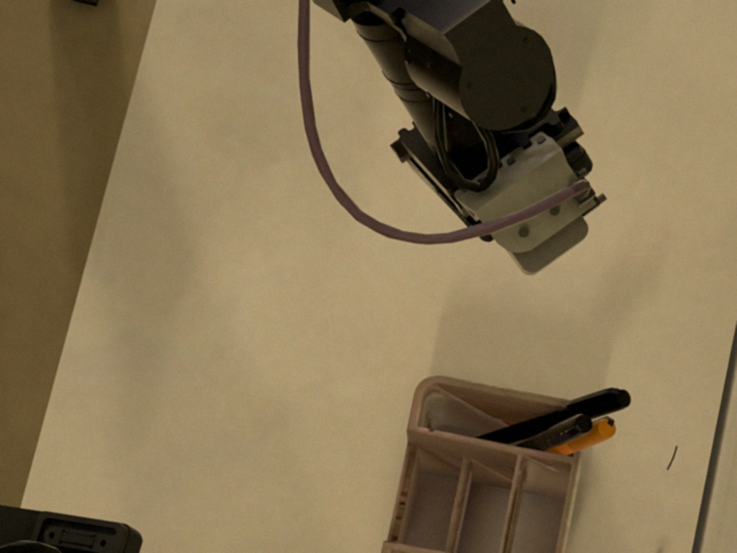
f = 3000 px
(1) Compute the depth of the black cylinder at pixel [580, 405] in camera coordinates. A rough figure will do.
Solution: 1.7 metres
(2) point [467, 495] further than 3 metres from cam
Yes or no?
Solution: No
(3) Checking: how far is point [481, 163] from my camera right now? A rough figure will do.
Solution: 1.6 metres
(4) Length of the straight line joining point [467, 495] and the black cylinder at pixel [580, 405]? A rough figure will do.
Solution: 0.1 metres
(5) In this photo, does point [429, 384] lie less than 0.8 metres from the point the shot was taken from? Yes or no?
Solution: No
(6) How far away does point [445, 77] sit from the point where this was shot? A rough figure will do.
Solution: 1.5 metres
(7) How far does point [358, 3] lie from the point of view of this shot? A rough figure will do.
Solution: 1.6 metres
